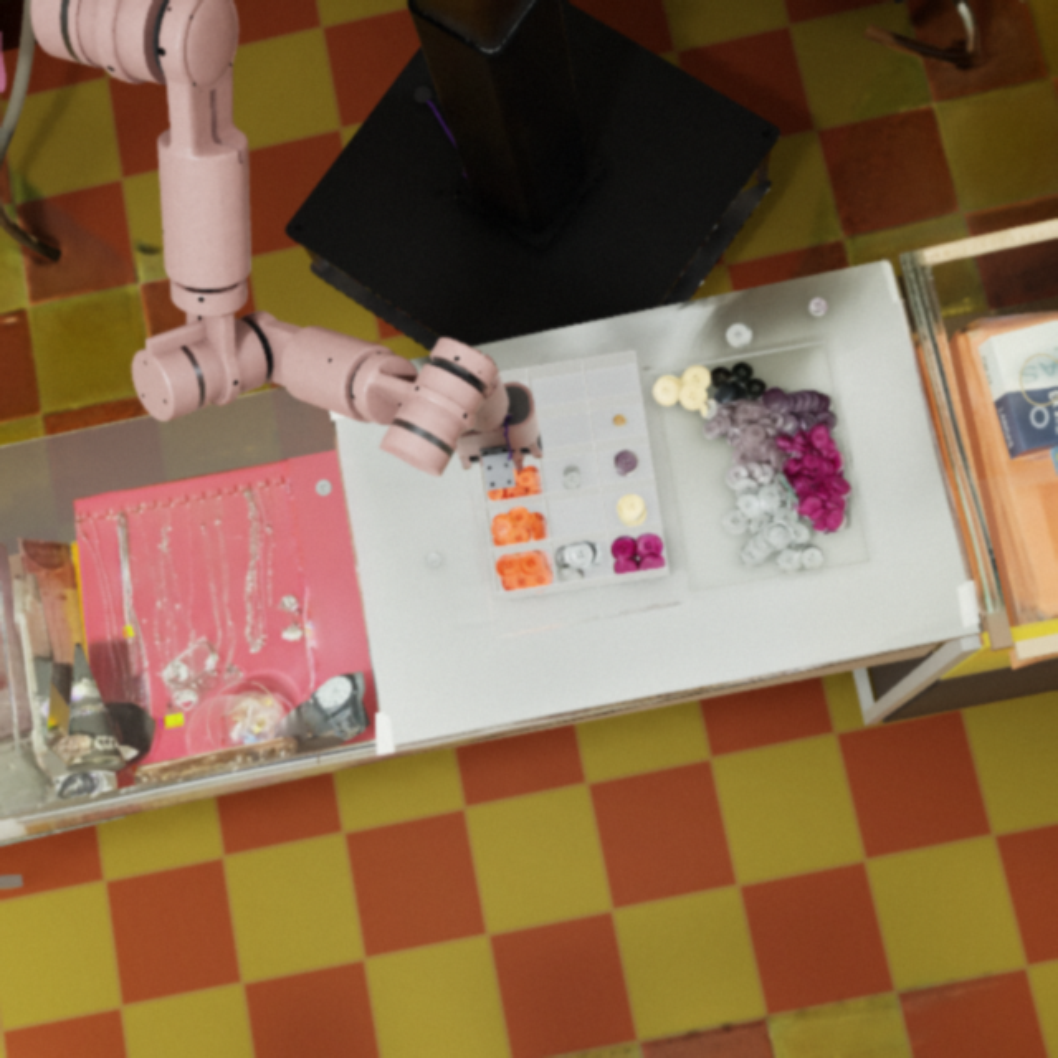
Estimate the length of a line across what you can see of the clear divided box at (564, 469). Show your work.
Real size ≈ 24.8 cm
Endpoints: (549, 363), (582, 588)
Size in the image = sqrt((582 - 549)^2 + (588 - 363)^2) = 227 px
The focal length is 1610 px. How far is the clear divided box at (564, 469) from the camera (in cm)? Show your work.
Depth = focal length * real size / size in the image = 1610 * 24.8 / 227 = 175.9 cm
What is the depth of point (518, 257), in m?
2.496
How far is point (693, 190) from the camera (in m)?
2.488
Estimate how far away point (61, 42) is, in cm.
127.4
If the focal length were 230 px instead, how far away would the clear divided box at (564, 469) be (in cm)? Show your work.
Depth = focal length * real size / size in the image = 230 * 24.8 / 227 = 25.1 cm
